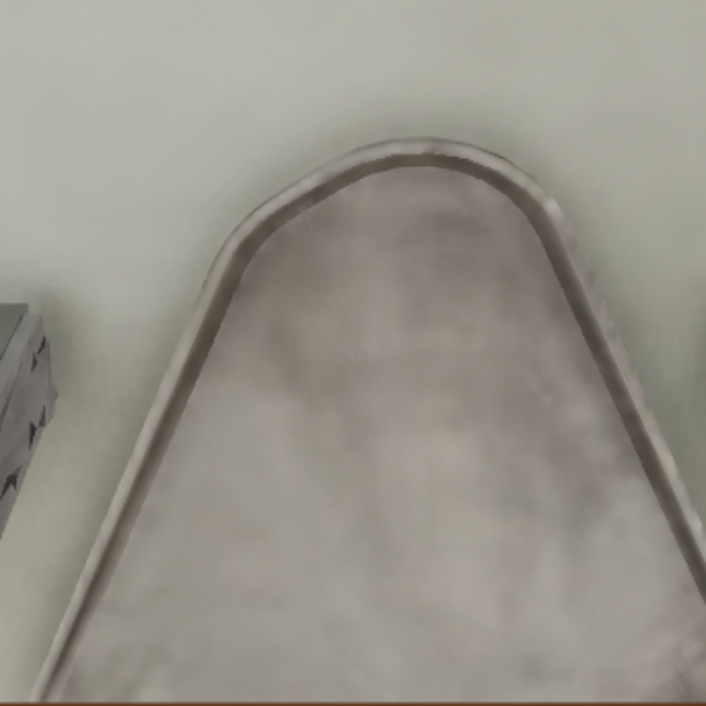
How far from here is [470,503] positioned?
0.607 feet

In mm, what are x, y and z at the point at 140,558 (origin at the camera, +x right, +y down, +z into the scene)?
(-31, 30, 195)

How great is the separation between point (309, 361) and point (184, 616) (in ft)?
0.158

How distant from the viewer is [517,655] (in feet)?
0.642

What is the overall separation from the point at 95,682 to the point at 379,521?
0.055 m

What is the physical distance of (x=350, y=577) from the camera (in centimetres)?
19.2

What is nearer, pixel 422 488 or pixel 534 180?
pixel 534 180

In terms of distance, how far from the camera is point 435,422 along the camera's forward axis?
0.590 feet

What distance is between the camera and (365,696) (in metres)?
0.201

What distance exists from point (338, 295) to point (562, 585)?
0.184ft

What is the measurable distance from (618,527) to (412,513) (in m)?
0.030

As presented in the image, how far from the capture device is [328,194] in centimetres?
16.6

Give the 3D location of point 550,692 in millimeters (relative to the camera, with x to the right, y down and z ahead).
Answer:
(30, 51, 199)

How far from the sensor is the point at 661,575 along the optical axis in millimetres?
194

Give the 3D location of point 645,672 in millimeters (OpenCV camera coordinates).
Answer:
(44, 48, 200)

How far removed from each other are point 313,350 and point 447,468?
0.084 feet

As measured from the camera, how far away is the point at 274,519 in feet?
0.621

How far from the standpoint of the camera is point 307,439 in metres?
0.182

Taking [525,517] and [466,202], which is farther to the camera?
[525,517]

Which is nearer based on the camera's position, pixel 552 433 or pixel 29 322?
pixel 29 322
